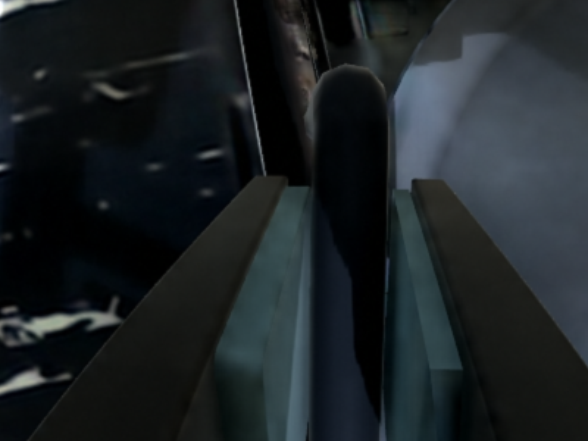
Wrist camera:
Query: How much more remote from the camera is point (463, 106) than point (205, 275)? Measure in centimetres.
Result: 5.2
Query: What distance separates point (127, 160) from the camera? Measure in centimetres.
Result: 20.7
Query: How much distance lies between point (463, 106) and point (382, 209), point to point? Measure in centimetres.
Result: 4.1
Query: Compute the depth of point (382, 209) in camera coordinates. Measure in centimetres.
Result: 6.2
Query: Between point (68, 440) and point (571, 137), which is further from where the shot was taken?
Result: point (571, 137)
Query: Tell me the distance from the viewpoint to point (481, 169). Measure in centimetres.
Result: 8.8
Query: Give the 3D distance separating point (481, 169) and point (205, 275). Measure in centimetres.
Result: 6.2
